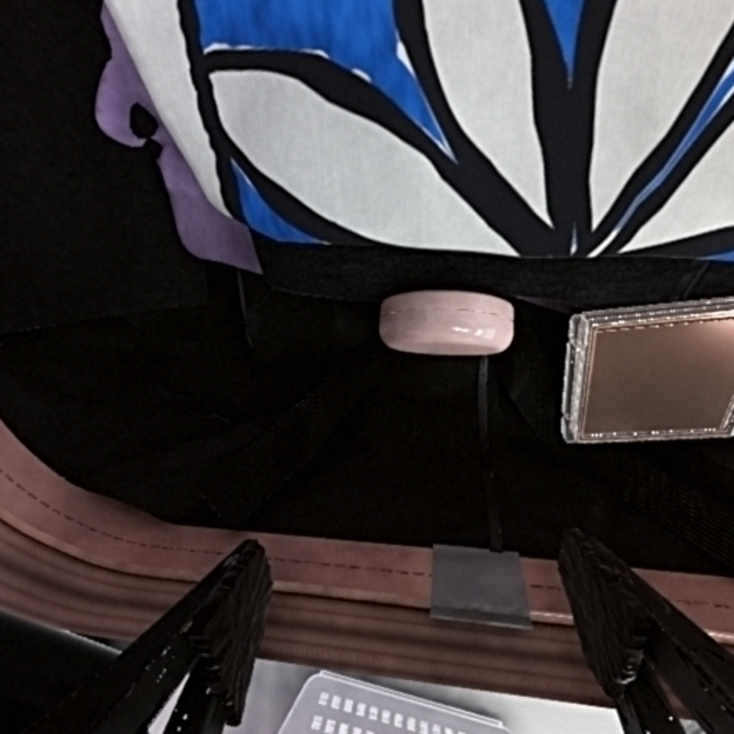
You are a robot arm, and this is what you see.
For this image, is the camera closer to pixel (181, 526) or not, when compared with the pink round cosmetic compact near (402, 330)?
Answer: nope
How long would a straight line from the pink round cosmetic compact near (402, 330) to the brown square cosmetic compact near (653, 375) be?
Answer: 101 mm
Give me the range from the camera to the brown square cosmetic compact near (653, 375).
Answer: 117 mm
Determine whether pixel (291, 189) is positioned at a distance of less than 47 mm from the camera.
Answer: nope
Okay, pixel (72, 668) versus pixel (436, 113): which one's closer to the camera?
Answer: pixel (436, 113)
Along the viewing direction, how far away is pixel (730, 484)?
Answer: 117 mm
